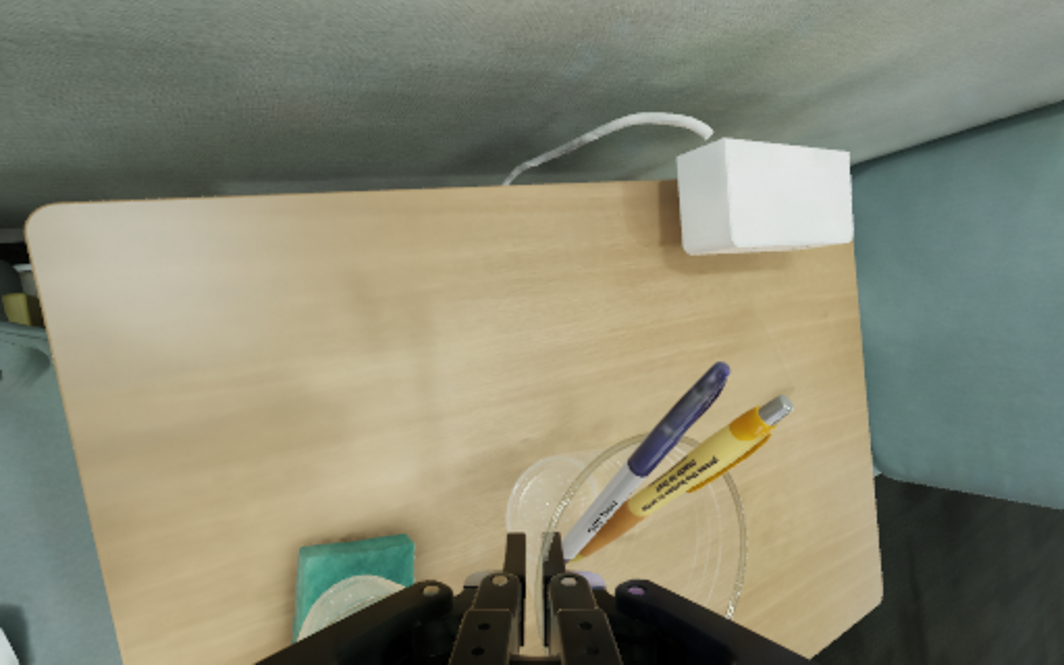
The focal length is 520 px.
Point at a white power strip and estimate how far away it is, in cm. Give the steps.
Location: (790, 210)
Edge pixels: (762, 141), (767, 251)
Apparent size = sqrt((767 - 762)^2 + (251 - 141)^2) = 110 px
Physical size: about 7.3 cm
Distance from the camera = focal length * physical size / apparent size = 520 * 7.3 / 110 = 34.5 cm
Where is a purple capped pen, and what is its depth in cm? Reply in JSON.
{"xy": [639, 462], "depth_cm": 18.1}
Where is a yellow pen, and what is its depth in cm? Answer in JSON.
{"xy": [709, 468], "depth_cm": 18.6}
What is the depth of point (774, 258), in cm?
48.2
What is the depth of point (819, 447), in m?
0.520
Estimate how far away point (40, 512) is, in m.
0.452
